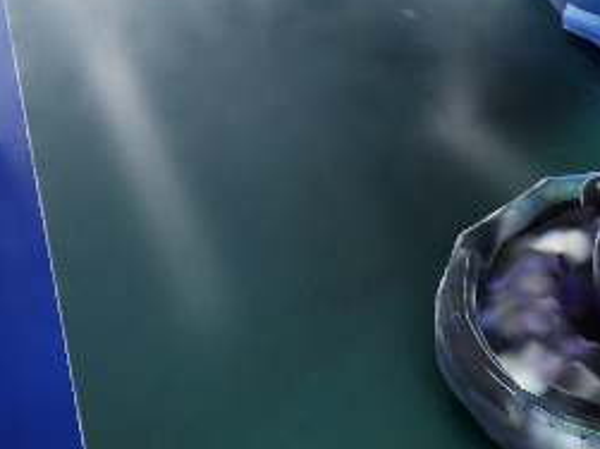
how far past the surface at column 362, row 404 is the surface at column 235, row 20, depth-wise approximately 10.3 cm
Which is further off, the surface at column 362, row 77 or the surface at column 29, row 354? the surface at column 29, row 354
Taking depth into account, what's the distance between the surface at column 362, row 404 and the surface at column 362, row 77? approximately 8.4 cm
What distance is the surface at column 283, row 106 from the camera at? approximately 16.4 cm
What's the depth to the surface at column 130, row 80? approximately 18.4 cm
Depth to the surface at column 481, row 337, please. approximately 9.0 cm
